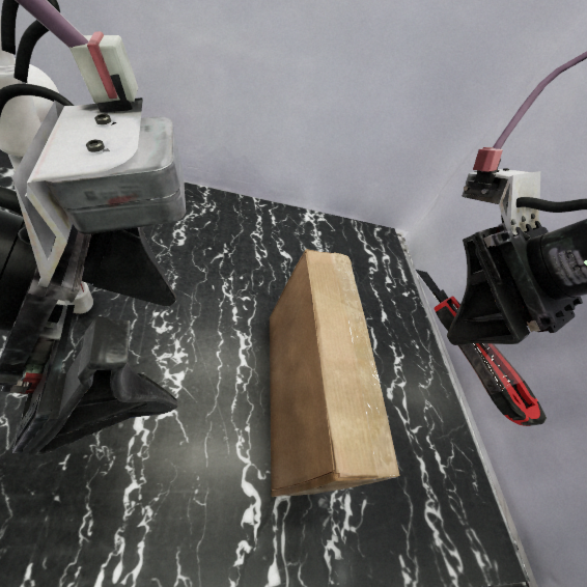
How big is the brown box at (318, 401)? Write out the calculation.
Actual size ≈ 26.3 cm
Opposite edges: (292, 271), (336, 490)
Size in the image = √((336 − 292)² + (490 − 271)²) = 223 px
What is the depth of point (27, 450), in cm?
14.9
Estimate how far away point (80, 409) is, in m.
0.161
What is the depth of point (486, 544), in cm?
42.1
